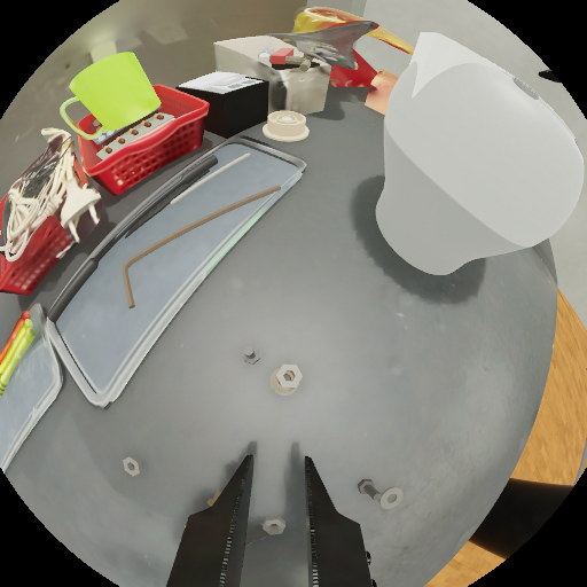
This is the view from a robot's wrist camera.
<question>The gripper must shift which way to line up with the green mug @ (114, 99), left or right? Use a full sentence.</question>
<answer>To reach the green mug @ (114, 99), the hand has to go left.</answer>
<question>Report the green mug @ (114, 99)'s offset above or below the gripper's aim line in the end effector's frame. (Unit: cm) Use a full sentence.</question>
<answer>The TCP, moving up or down in the tool frame to center on the green mug @ (114, 99), needs to go 24.7 centimeters up.</answer>
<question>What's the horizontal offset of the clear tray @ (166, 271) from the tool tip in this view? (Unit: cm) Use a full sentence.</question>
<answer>I need to move sideways to line up with the clear tray @ (166, 271), and the move is 7.9 centimeters to the left.</answer>
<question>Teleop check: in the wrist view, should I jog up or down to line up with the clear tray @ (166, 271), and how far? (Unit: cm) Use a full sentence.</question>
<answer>In end-effector coordinates, the vertical delta from the gripper's pointing axis to the clear tray @ (166, 271) is 6.3 centimeters up.</answer>
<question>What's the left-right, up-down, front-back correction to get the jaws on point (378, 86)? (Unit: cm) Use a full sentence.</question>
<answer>The TCP reaches point (378, 86) after a tool-frame translation of 13.6 centimeters to the right, 33.7 centimeters up and 24.2 centimeters forward.</answer>
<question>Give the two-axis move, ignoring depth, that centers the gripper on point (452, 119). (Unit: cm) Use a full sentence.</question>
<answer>The lateral and vertical move bringing the gripper in line with point (452, 119) is 7.0 centimeters to the right and 13.4 centimeters up.</answer>
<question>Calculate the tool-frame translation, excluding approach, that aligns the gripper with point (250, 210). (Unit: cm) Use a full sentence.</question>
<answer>Aligning the claw with point (250, 210) in gripper coordinates takes 2.6 centimeters to the left and 10.4 centimeters up.</answer>
